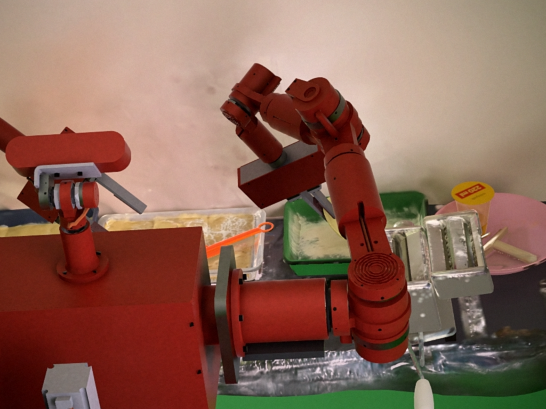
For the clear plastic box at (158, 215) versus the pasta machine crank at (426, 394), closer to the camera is the pasta machine crank.
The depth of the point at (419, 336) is 2.3 meters.
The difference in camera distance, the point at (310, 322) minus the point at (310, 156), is -0.5 meters.
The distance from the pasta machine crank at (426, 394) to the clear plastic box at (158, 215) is 0.7 meters.
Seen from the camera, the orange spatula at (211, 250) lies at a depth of 2.5 meters.
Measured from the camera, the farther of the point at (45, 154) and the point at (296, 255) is the point at (296, 255).
